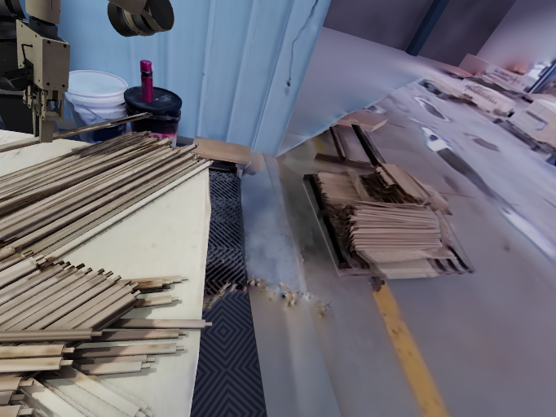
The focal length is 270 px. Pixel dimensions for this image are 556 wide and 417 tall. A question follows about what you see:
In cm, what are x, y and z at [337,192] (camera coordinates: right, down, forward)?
(44.3, -11.5, 196.5)

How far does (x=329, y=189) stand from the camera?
1.964 meters

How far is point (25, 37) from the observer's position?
424 millimetres

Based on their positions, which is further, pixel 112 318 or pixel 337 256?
pixel 337 256

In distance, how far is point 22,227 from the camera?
0.418m

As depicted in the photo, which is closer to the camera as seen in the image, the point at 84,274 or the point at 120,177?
the point at 84,274

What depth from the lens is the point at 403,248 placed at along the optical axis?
159.8 centimetres

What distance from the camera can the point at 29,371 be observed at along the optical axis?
0.971ft

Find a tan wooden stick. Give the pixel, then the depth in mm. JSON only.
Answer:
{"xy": [18, 366], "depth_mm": 283}

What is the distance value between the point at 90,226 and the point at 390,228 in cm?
162.5

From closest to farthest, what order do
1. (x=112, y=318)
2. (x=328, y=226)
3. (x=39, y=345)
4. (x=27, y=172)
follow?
1. (x=39, y=345)
2. (x=112, y=318)
3. (x=27, y=172)
4. (x=328, y=226)

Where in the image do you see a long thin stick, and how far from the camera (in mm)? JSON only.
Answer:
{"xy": [5, 147], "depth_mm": 472}

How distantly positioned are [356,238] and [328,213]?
32.1cm

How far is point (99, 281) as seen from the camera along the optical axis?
37.5 cm

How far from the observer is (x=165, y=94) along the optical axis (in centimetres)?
169.3

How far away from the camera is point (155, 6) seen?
58.7cm

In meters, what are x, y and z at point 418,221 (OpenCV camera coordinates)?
(0.959, 0.092, 1.848)

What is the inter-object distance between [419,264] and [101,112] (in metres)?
2.147

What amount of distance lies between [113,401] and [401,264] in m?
1.669
